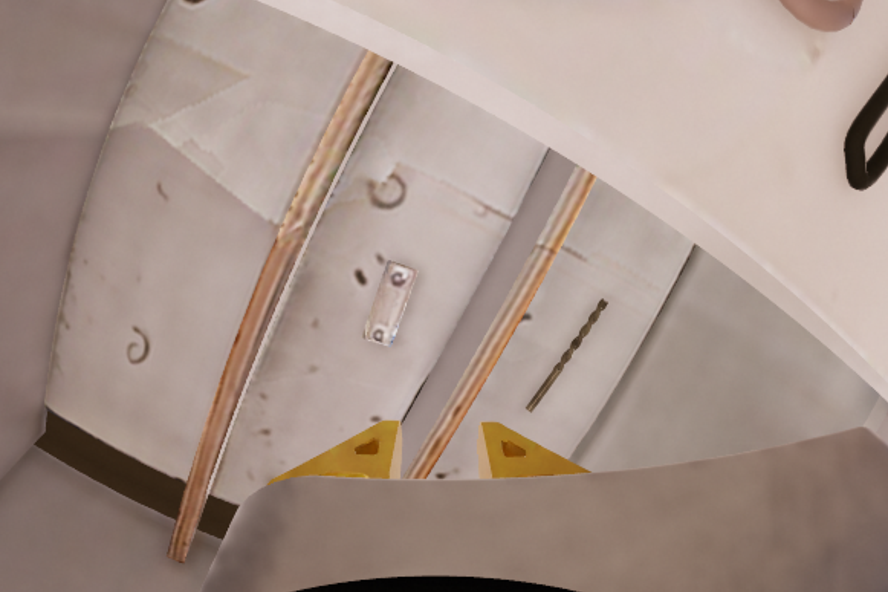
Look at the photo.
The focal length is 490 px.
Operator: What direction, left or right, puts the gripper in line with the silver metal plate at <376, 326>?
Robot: left
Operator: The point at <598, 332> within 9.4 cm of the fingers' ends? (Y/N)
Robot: N.
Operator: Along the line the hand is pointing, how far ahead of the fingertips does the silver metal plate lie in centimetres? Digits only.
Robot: 11.1
